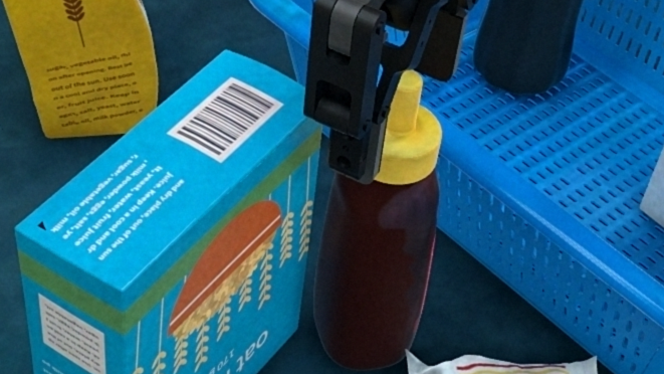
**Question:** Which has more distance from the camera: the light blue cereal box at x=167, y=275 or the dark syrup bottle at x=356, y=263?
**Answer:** the dark syrup bottle

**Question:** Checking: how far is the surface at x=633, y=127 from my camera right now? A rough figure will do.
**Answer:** roughly 32 inches

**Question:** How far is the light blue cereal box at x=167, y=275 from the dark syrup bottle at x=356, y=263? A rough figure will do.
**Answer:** roughly 5 inches

